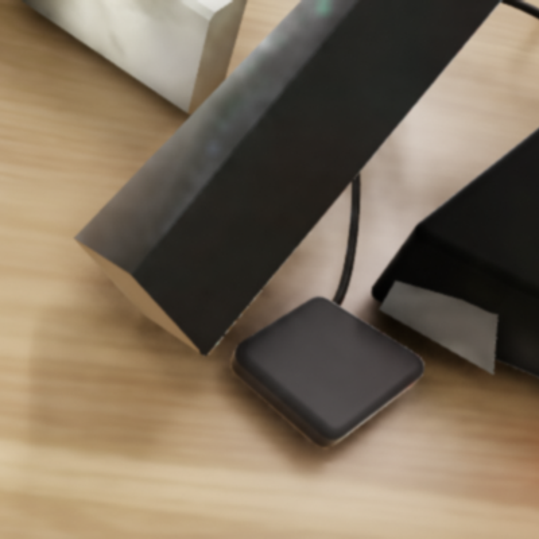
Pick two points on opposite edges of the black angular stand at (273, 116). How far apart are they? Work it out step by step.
Real size ≈ 3.7 cm
Endpoints: (227, 78), (351, 181)
Size in the image = √((351 - 227)² + (181 - 78)²) = 161 px
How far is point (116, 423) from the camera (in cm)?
18.3
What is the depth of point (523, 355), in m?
0.200
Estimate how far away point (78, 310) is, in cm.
19.7
